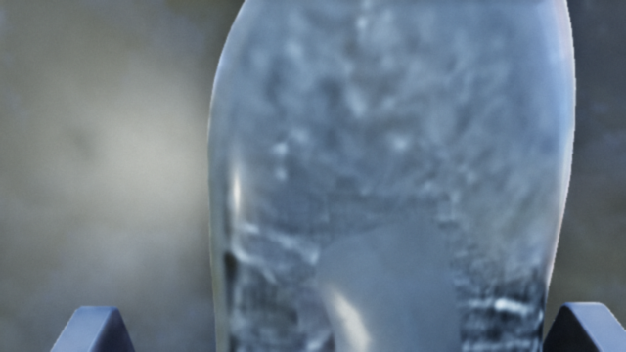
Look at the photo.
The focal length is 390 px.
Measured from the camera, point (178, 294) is 0.12 m away.
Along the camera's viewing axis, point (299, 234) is 0.07 m out.
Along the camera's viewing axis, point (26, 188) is 0.12 m out.
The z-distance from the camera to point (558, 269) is 0.12 m.
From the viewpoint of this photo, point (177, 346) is 0.12 m away.
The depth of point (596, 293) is 0.12 m.
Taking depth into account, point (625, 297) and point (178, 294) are 0.14 m apart.
